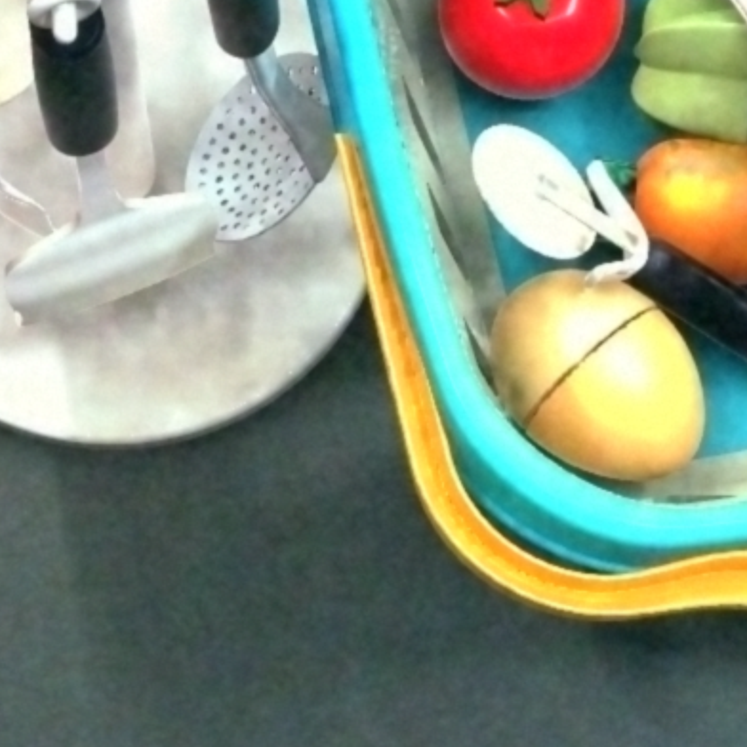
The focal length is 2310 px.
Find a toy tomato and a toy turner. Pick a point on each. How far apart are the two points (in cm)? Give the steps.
Toy tomato: at (526, 20), depth ≈ 56.4 cm
Toy turner: at (149, 248), depth ≈ 51.5 cm
Difference across the image ≈ 10.8 cm
Depth difference = 56.4 - 51.5 = 4.9 cm
Total distance = sqrt(difference across the image^2 + depth difference^2) = sqrt(10.8^2 + 4.9^2) = 11.9 cm
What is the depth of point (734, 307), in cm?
55.2
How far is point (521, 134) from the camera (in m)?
0.548
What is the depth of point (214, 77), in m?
0.593
